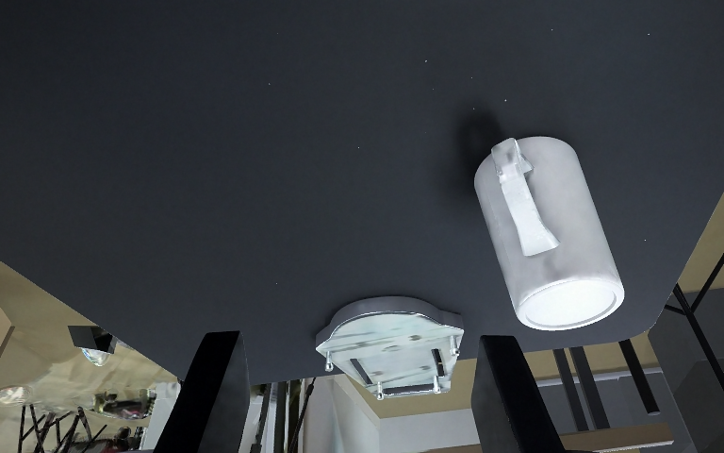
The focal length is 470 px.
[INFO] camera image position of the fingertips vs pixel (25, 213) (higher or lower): lower
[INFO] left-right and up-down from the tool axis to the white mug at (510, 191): 3.8 in to the right; 2.0 in down
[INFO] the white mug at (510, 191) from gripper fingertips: 9.2 in
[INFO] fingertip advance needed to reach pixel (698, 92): 10.4 in
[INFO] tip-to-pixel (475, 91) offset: 3.2 in to the right; 0.1 in up; 10.2 in forward
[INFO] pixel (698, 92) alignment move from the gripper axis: 9.5 in to the right; 0.0 in up
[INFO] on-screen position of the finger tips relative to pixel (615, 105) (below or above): below
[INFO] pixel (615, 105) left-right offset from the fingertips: 7.3 in to the right
